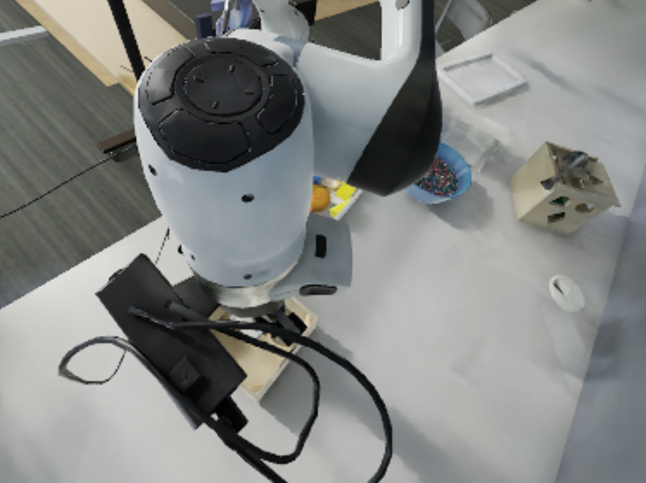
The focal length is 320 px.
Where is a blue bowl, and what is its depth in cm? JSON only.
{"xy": [456, 161], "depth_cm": 77.9}
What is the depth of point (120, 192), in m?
1.703
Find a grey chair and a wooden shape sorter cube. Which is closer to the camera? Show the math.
Grey chair: pixel (465, 6), depth ≈ 148.8 cm
Wooden shape sorter cube: pixel (536, 209), depth ≈ 74.5 cm
Comparison: 74.5 < 148.8
Closer to the camera: wooden shape sorter cube
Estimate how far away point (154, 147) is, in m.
0.131
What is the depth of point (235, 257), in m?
0.182
